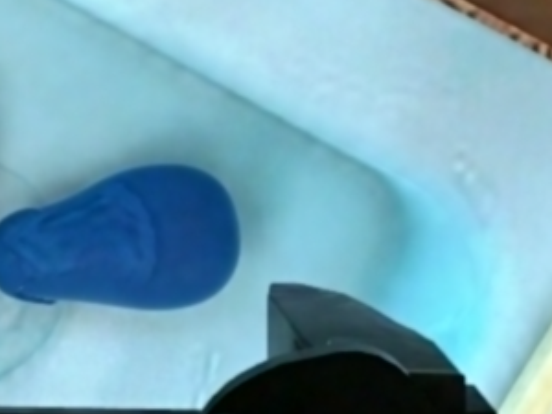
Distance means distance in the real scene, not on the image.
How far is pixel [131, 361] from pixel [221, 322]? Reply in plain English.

About 2.5cm.

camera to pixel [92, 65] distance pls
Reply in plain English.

Estimated at 24.9cm.

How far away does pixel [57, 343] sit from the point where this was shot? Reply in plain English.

Maybe 25.7cm.

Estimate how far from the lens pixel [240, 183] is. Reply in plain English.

Close to 25.6cm.

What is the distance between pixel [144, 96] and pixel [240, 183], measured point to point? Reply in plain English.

Somewhere around 3.2cm.

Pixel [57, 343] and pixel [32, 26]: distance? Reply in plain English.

It's about 7.9cm.

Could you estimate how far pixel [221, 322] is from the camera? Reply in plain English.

I'd say 26.0cm.

